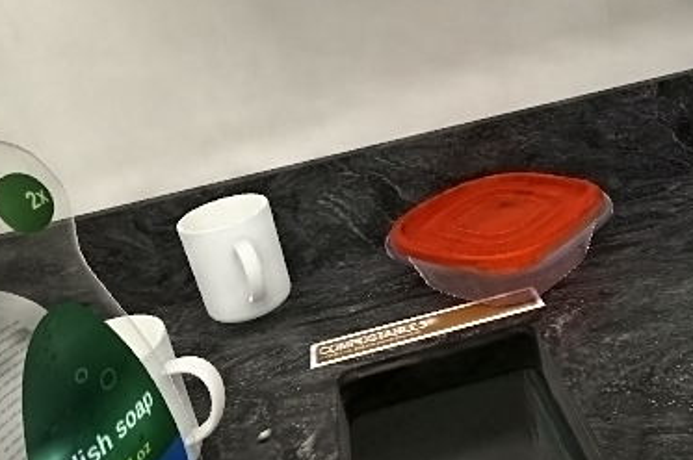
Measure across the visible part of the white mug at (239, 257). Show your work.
Real size ≈ 7.4 cm
Endpoints: (193, 273), (280, 244)
Size in the image = √((280 - 193)² + (273 - 244)²) = 92 px
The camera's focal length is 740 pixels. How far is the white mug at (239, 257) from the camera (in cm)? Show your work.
Depth = focal length × real size / size in the image = 740 × 7.4 / 92 = 59.5 cm
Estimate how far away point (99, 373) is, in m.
0.32
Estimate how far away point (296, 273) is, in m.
0.70
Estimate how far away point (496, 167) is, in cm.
70.2
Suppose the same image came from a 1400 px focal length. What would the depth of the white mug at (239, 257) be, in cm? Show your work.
Depth = focal length × real size / size in the image = 1400 × 7.4 / 92 = 112.6 cm
